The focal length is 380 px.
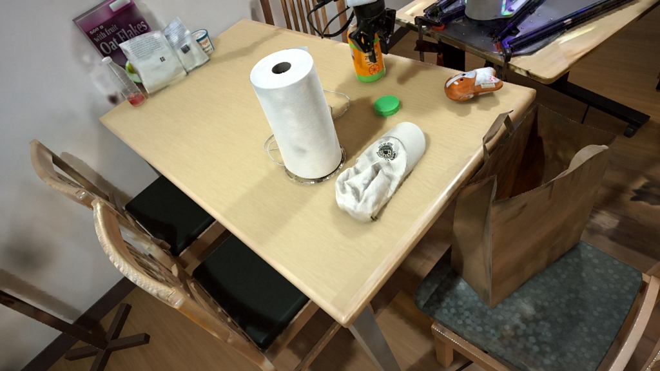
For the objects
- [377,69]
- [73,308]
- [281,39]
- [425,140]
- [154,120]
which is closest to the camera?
[425,140]

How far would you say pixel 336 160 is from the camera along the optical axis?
3.122 ft

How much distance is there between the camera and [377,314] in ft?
4.890

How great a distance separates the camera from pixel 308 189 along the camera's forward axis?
95.4 cm

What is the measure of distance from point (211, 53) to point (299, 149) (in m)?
0.940

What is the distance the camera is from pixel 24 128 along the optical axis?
1320 millimetres

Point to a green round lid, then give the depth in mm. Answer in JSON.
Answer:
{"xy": [383, 107], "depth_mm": 1053}

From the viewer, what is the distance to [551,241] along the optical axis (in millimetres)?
897

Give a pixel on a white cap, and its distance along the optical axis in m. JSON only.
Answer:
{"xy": [380, 183], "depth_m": 0.842}

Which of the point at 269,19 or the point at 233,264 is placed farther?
the point at 269,19

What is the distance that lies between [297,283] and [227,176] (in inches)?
16.33

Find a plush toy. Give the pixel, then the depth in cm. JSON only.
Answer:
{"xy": [460, 89], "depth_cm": 97.6}

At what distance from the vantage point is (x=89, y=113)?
1451 millimetres

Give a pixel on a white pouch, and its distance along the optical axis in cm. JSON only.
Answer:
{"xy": [154, 45], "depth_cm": 139.9}

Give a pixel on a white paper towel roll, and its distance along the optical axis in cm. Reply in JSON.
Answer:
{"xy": [316, 137], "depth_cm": 86.1}

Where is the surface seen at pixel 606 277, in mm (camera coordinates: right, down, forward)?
(675, 225, 934)

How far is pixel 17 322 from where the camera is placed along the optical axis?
154.5 cm

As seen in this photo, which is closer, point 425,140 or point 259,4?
point 425,140

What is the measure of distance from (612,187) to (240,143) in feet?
4.935

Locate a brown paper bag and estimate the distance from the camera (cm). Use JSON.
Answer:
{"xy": [519, 209], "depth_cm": 74.6}

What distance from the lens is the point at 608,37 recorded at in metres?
1.098

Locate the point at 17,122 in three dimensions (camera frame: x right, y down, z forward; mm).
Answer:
(-1061, -213, 1299)

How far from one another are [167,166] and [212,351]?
33.09 inches
